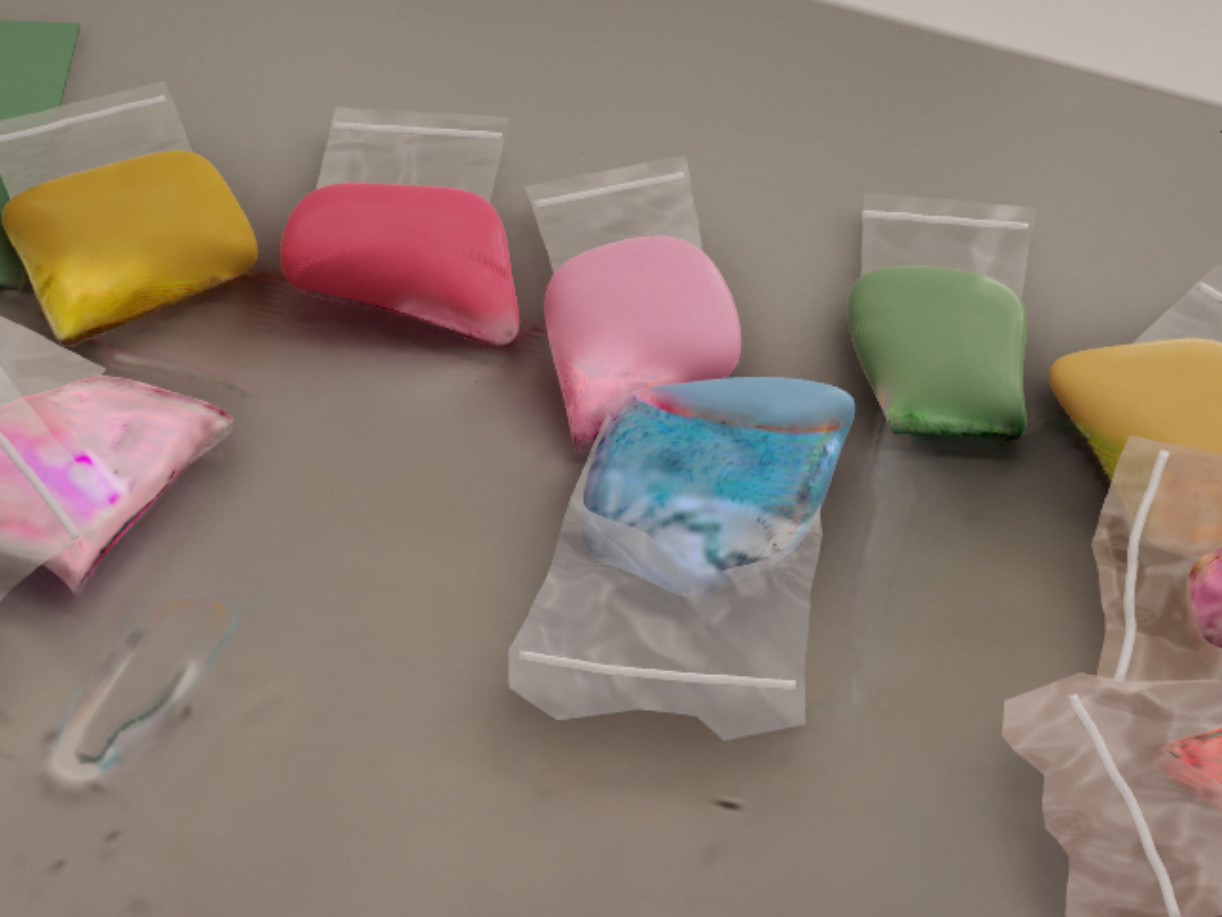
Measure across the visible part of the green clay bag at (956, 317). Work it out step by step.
True size ≈ 4.1 cm
Endpoints: (847, 313), (1026, 321)
Apparent size = sqrt((1026 - 847)^2 + (321 - 313)^2) = 179 px
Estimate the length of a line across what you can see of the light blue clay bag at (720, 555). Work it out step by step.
True size ≈ 5.5 cm
Endpoints: (561, 530), (814, 571)
Apparent size = sqrt((814 - 561)^2 + (571 - 530)^2) = 256 px
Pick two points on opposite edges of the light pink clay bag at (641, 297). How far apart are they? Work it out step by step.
True size ≈ 4.2 cm
Endpoints: (545, 320), (723, 278)
Apparent size = sqrt((723 - 545)^2 + (320 - 278)^2) = 183 px
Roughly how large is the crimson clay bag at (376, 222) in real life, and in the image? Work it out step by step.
True size ≈ 5.1 cm
Endpoints: (288, 218), (503, 230)
Apparent size = sqrt((503 - 288)^2 + (230 - 218)^2) = 215 px
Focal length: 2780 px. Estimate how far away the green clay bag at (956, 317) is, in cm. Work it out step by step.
Distance from the camera = focal length * true size / apparent size = 2780 * 4.1 / 179 = 63.7 cm
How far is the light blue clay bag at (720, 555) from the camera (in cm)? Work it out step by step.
Distance from the camera = focal length * true size / apparent size = 2780 * 5.5 / 256 = 59.7 cm
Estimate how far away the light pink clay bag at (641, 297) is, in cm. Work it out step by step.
Distance from the camera = focal length * true size / apparent size = 2780 * 4.2 / 183 = 63.8 cm
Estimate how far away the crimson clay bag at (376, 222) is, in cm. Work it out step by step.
Distance from the camera = focal length * true size / apparent size = 2780 * 5.1 / 215 = 65.9 cm
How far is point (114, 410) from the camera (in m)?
0.627
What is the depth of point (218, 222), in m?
0.661
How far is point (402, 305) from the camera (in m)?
0.650
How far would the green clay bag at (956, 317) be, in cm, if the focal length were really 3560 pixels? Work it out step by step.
Distance from the camera = focal length * true size / apparent size = 3560 * 4.1 / 179 = 81.5 cm
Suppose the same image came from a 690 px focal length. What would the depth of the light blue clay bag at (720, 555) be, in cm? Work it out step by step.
Distance from the camera = focal length * true size / apparent size = 690 * 5.5 / 256 = 14.8 cm
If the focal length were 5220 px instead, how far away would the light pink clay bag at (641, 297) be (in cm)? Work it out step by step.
Distance from the camera = focal length * true size / apparent size = 5220 * 4.2 / 183 = 119.8 cm
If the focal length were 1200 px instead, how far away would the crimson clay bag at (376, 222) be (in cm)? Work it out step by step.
Distance from the camera = focal length * true size / apparent size = 1200 * 5.1 / 215 = 28.5 cm
